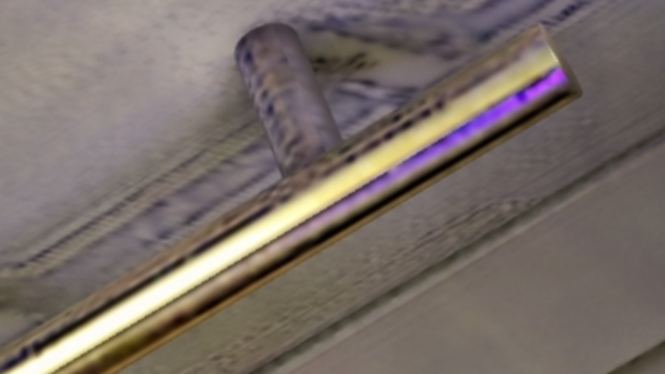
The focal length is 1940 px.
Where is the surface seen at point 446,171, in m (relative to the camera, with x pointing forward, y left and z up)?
(0.261, -0.015, 0.002)

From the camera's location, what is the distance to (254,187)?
0.310 m

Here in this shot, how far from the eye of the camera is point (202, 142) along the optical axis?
29.7 cm

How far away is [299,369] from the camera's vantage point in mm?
359

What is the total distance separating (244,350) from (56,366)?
3.05 inches

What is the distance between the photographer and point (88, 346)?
27.1cm

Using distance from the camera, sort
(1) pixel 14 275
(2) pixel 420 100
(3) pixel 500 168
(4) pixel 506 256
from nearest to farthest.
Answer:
(2) pixel 420 100 → (1) pixel 14 275 → (3) pixel 500 168 → (4) pixel 506 256

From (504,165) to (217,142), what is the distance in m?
0.055

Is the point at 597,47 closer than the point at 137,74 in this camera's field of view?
No

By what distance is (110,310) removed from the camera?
0.270 meters

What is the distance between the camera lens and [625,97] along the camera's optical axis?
323mm

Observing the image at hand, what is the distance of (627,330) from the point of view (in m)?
0.388

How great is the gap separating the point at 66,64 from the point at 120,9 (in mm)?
12

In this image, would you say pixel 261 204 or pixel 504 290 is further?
pixel 504 290

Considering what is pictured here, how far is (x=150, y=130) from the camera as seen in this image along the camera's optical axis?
11.44 inches

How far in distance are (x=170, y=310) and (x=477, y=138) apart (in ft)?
0.161

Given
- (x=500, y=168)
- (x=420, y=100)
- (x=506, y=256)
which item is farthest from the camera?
(x=506, y=256)

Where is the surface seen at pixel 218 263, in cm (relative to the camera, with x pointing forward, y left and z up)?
(26.6, 1.6, -1.1)

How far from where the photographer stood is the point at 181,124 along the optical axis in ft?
0.958

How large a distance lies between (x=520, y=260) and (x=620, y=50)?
57 millimetres

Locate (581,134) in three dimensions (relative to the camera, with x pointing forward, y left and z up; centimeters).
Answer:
(32.7, -4.2, 0.9)

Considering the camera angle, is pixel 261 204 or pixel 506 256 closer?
pixel 261 204

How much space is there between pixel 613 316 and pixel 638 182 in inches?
1.69
